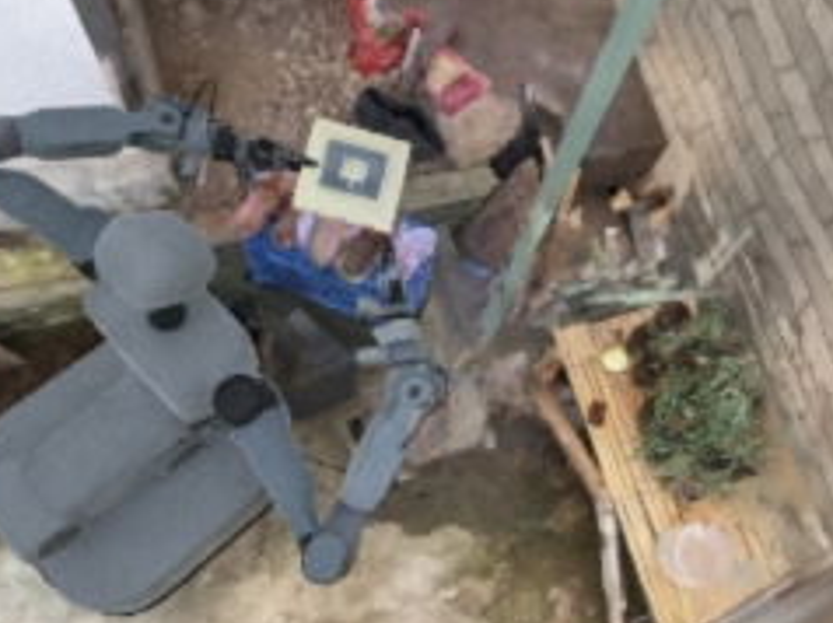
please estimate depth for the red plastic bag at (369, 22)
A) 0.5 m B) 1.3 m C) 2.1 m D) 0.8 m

C) 2.1 m

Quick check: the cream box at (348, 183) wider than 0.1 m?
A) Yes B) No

A) Yes

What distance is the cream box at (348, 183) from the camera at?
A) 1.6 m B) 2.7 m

A) 1.6 m

